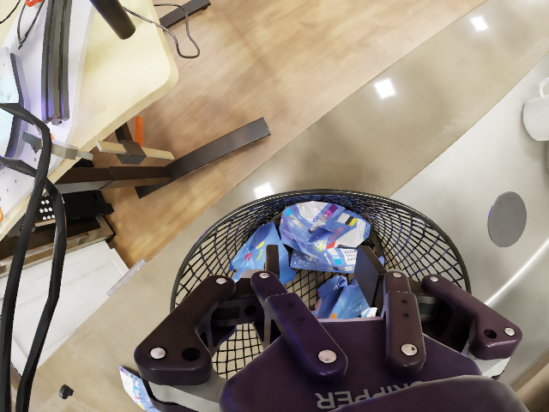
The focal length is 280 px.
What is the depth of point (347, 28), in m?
1.040
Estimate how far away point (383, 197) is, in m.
0.132
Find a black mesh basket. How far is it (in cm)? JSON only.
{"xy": [318, 192], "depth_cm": 13.6}
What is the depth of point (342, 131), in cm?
23.6
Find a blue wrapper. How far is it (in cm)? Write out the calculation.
Pixel: (308, 226)
Edges: (282, 213), (334, 234)
Size in the image = √((334 − 282)² + (234 − 213)²) = 56 px
Actual size ≈ 4.1 cm
Depth = focal length × actual size / size in the image = 280 × 4.1 / 56 = 20.5 cm
